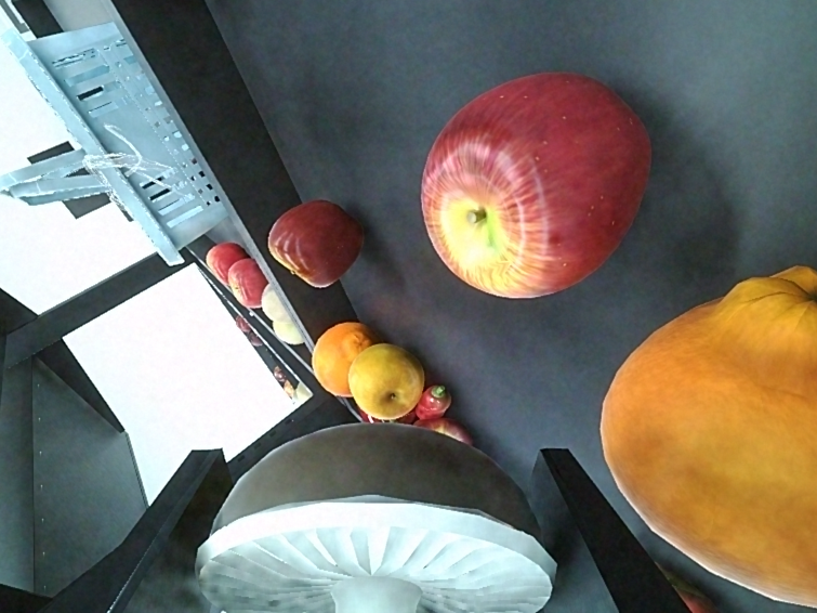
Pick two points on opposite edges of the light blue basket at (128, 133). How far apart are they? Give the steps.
Physical span ≈ 18.3 cm
Opposite edges: (7, 198), (156, 109)
Span in pixels = sqrt((156 - 7)^2 + (198 - 109)^2) = 174 px
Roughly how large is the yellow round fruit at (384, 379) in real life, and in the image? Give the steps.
Physical span ≈ 8.4 cm
Opposite edges: (359, 354), (413, 407)
Span in pixels = sqrt((413 - 359)^2 + (407 - 354)^2) = 76 px
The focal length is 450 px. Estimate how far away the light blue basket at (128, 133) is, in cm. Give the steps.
Distance = focal length * physical span / span in pixels = 450 * 18.3 / 174 = 47.3 cm
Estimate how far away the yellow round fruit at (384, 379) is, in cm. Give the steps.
Distance = focal length * physical span / span in pixels = 450 * 8.4 / 76 = 49.7 cm
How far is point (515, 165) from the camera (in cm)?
13.4
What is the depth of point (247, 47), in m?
0.391
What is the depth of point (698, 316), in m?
0.146
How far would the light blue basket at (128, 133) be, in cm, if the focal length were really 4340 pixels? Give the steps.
Distance = focal length * physical span / span in pixels = 4340 * 18.3 / 174 = 456.4 cm
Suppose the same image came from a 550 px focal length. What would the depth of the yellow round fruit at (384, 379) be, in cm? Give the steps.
Distance = focal length * physical span / span in pixels = 550 * 8.4 / 76 = 60.8 cm
